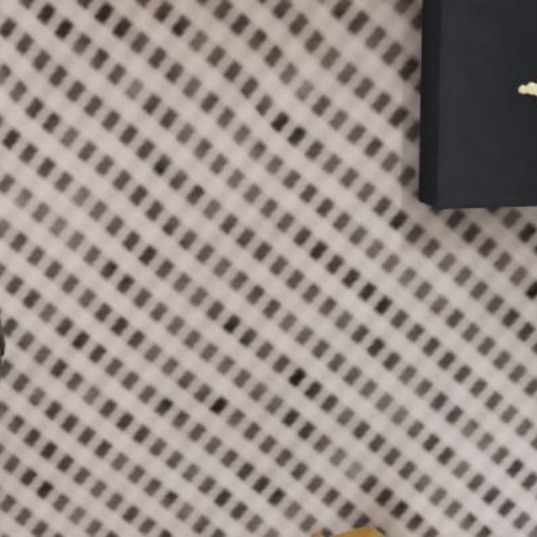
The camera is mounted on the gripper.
The along-axis distance from the fingertips to point (463,168) works out to 44 millimetres.
Ignoring sideways offset, point (371,532) is ahead of the fingertips along the gripper's axis by 21 millimetres.
The lateral shift required before the jaws line up with point (371,532) is 20 millimetres to the right.
The off-center distance of point (463,168) from the gripper centerline is 31 millimetres to the right.
